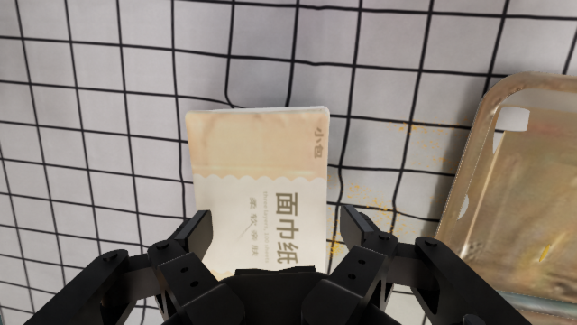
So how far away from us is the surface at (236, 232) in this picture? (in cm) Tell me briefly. Roughly 14.9cm from the viewpoint.
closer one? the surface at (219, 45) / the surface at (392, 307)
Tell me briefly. The surface at (219, 45) is in front.
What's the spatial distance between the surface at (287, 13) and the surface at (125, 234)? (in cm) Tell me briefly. ~25.7cm
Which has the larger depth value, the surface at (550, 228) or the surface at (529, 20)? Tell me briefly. The surface at (550, 228) lies farther out.
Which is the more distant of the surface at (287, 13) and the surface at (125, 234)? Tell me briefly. The more distant is the surface at (125, 234).
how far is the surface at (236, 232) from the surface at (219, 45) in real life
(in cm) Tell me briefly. approx 14.5cm
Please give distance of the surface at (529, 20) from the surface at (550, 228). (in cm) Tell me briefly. Straight line: 15.8cm.
